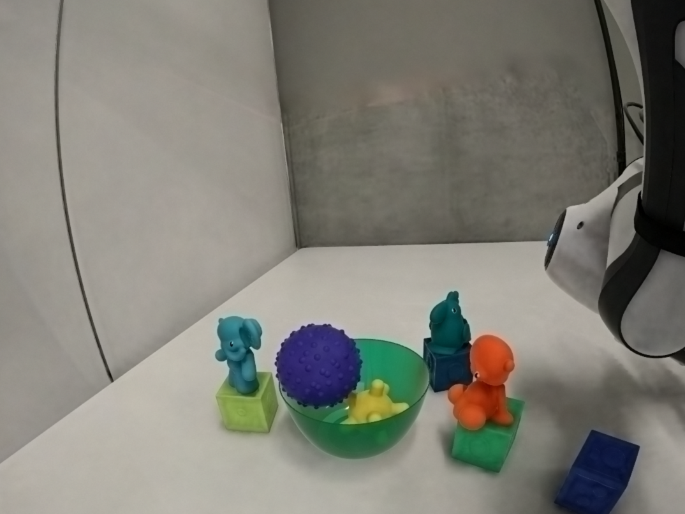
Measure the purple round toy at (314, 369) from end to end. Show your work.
Actual span ~ 7.9 cm
Edges: (289, 397), (346, 335)
Span in the image = sqrt((346 - 289)**2 + (397 - 335)**2) = 84 px
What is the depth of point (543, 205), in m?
1.001
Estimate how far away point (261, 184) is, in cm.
100.1
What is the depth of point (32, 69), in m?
0.315
